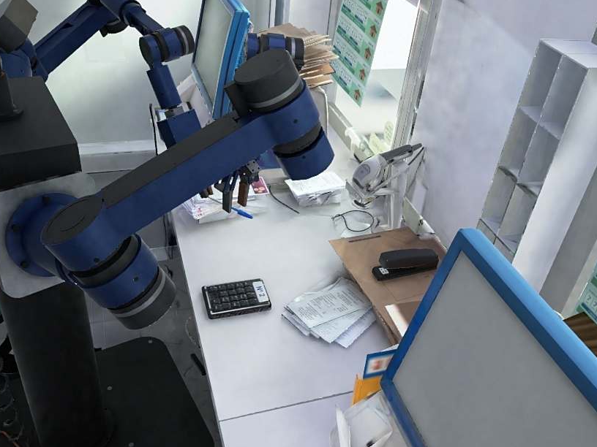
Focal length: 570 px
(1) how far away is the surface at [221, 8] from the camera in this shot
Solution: 1.40 m
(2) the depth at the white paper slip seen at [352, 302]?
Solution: 1.26 m
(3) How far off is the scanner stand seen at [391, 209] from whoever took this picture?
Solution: 1.50 m
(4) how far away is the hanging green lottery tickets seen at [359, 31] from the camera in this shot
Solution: 1.68 m
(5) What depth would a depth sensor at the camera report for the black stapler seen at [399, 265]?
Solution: 1.23 m
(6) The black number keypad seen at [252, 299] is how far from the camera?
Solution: 1.24 m
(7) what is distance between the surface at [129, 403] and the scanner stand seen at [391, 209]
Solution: 0.88 m
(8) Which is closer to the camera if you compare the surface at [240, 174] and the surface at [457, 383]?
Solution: The surface at [457, 383]
